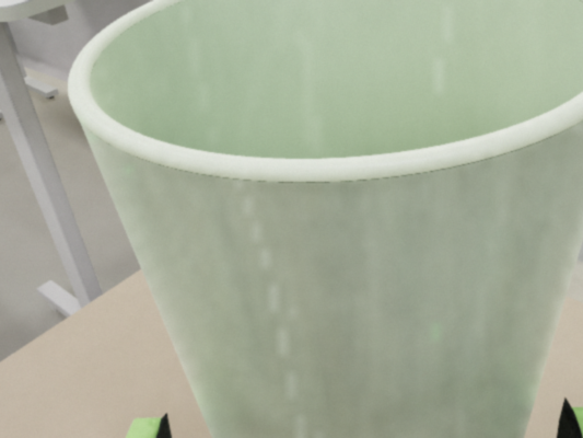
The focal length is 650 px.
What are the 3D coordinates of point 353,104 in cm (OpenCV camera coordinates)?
(1.5, -2.7, 15.5)

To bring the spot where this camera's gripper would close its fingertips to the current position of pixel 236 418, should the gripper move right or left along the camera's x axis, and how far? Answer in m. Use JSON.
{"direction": "left", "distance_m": 0.026}

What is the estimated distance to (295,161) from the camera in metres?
0.072

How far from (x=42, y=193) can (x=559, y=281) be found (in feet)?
4.131

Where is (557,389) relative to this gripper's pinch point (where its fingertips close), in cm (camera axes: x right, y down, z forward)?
(8.0, 1.5, 7.3)

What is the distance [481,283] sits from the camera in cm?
8.5

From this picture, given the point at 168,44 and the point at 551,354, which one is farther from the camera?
the point at 551,354

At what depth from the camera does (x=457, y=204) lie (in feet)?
0.244

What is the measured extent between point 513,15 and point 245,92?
0.059m

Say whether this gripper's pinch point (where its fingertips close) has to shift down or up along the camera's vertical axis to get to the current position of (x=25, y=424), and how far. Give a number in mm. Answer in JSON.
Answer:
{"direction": "down", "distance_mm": 31}

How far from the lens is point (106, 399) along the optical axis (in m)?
0.253

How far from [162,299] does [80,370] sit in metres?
0.181

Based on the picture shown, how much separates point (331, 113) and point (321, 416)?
0.079m

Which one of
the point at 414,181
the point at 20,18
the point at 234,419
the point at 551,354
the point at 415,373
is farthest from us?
the point at 20,18

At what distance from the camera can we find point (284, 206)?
0.244ft

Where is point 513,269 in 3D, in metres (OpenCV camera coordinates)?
(0.030, 0.007, 0.086)

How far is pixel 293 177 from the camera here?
7.1 centimetres

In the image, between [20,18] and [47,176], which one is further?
[47,176]

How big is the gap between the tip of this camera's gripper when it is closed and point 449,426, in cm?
5.8

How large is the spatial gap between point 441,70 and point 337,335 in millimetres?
79

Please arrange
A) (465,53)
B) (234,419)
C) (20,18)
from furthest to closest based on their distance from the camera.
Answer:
1. (20,18)
2. (465,53)
3. (234,419)

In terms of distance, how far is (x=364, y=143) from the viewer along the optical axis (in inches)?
6.31

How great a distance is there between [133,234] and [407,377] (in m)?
0.046

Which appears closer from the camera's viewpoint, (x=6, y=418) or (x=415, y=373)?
(x=415, y=373)

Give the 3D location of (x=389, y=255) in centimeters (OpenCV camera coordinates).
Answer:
(1.2, 0.4, 7.8)

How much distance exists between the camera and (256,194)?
0.074m

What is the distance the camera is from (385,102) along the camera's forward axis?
153 mm
